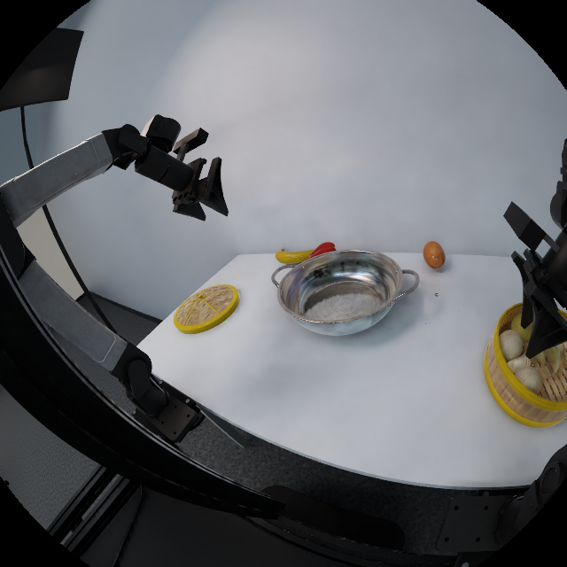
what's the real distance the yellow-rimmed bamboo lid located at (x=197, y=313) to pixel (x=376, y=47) Approx. 86.7 cm.
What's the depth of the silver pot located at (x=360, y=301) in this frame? Approx. 52.4 cm.
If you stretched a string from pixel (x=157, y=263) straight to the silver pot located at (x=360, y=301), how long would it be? Approx. 141.8 cm.
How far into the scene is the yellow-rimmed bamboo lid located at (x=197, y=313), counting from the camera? Approx. 62.6 cm.
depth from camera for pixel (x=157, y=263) Approx. 146.4 cm.
